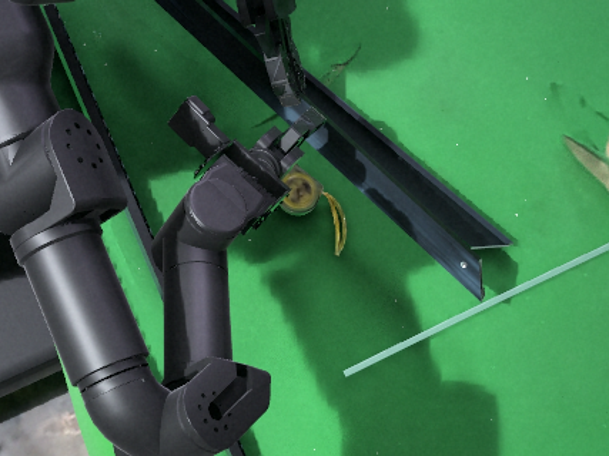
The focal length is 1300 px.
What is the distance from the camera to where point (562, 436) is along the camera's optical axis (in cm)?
184.0

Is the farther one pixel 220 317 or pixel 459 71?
pixel 459 71

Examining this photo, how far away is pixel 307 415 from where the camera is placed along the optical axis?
5.854ft

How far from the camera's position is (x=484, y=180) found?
190.5cm

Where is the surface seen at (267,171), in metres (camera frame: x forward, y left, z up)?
(1.599, 0.046, 0.069)

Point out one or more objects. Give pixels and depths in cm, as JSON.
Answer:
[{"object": "black metal bar", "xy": [236, 61], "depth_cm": 179.3}, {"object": "thin pale rod", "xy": [400, 348], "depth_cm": 181.7}, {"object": "tape measure", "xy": [295, 180], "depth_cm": 182.7}]

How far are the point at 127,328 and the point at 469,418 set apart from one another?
68.2cm

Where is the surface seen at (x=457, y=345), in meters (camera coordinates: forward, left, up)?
(1.843, -0.217, -0.167)

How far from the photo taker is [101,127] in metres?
1.779

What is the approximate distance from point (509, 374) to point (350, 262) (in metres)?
0.277

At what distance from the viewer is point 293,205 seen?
5.962 ft

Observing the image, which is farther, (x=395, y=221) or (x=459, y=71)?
(x=459, y=71)

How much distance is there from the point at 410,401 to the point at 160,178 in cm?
46.8

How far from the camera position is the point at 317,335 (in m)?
1.811

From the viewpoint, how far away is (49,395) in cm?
255.0

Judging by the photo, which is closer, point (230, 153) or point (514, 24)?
point (230, 153)

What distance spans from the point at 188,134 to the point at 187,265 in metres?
0.235

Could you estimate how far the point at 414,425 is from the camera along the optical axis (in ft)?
5.929
